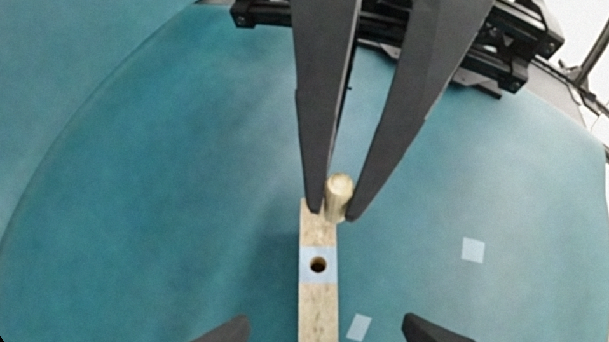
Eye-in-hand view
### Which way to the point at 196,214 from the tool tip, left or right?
left

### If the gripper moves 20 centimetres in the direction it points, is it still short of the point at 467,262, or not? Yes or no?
No.

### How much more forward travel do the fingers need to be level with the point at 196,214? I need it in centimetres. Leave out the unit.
9

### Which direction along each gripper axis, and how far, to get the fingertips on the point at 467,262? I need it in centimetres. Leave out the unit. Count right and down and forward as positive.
11, 2, 7

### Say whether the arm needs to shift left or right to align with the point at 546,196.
right

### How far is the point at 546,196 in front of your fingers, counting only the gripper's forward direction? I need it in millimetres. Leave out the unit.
100

